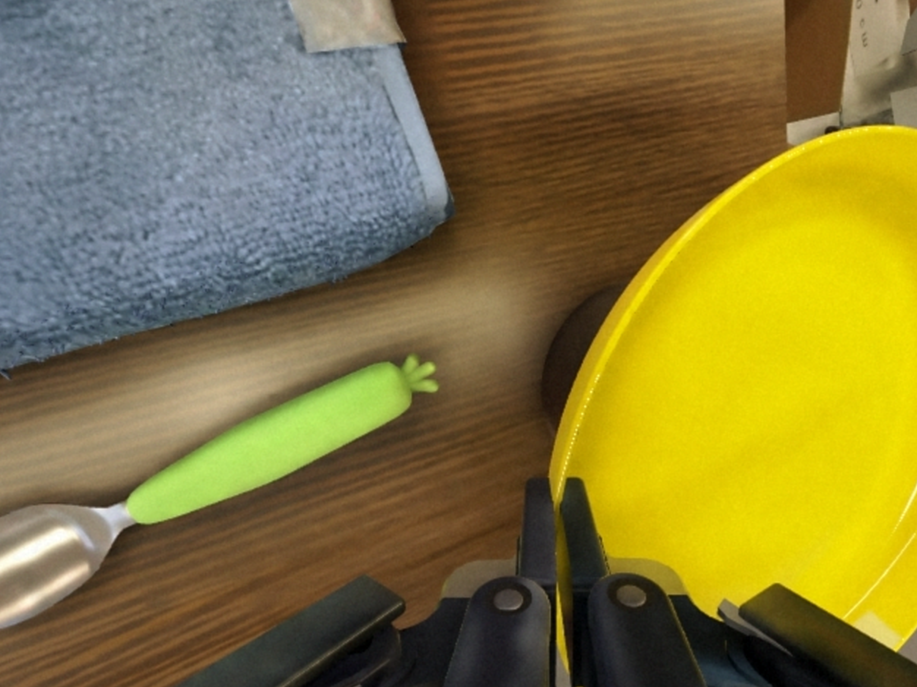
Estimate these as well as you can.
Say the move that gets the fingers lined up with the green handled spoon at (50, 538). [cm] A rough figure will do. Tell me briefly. Roughly 15cm left and 3cm down.
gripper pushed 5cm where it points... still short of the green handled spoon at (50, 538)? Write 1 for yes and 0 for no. 0
